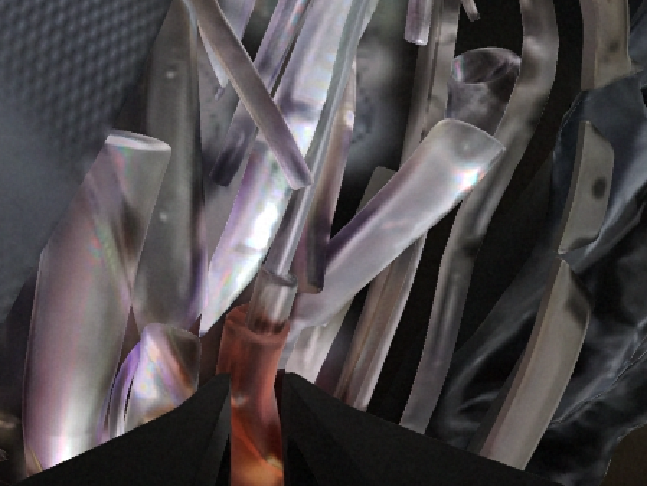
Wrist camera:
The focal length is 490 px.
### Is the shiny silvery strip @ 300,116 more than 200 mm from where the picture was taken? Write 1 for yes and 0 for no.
0

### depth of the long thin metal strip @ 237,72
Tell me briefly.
Roughly 102 mm from the viewpoint.

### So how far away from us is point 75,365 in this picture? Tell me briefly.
Roughly 98 mm.

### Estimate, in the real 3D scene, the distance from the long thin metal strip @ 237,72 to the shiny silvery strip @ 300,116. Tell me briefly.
Just about 17 mm.

